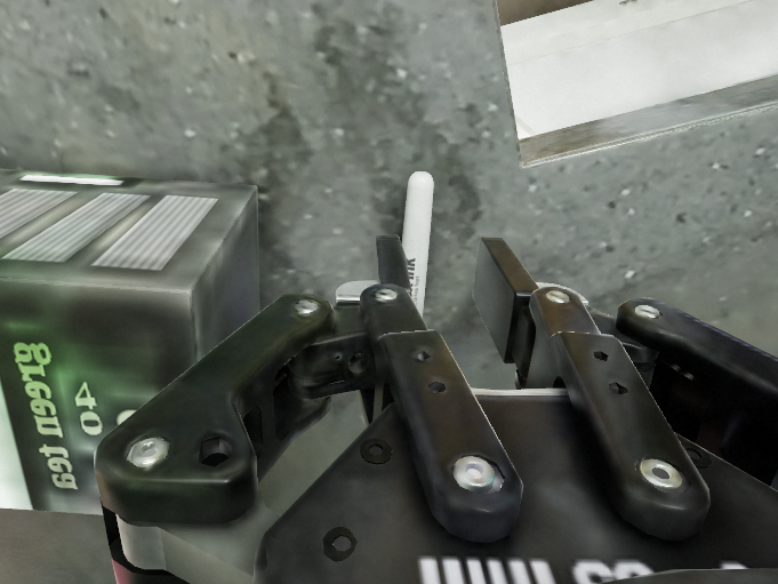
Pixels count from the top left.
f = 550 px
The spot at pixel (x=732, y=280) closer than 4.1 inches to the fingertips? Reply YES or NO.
NO.
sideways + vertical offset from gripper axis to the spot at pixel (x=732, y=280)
5.3 inches to the right; 1.2 inches down.
